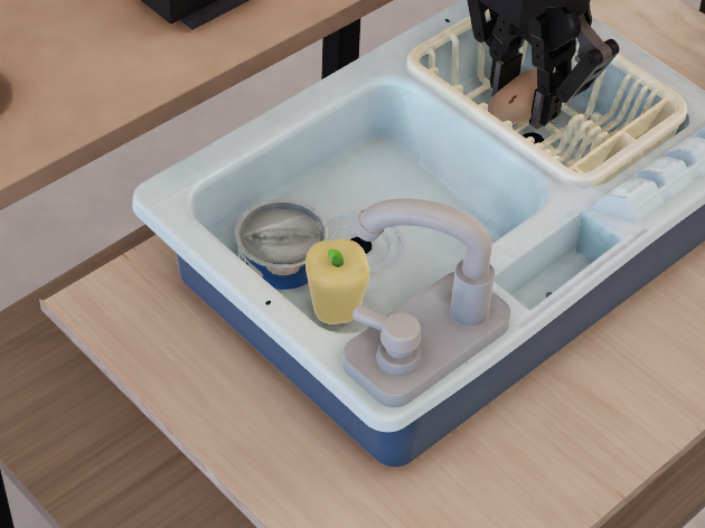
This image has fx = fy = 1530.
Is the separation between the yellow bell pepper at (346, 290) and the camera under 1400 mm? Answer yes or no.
yes
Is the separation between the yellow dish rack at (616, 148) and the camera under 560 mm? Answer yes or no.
no
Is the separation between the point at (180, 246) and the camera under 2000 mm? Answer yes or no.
yes
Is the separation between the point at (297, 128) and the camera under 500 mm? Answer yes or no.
no
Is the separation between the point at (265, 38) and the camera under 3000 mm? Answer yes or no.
yes
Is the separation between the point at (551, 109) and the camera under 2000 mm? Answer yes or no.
yes
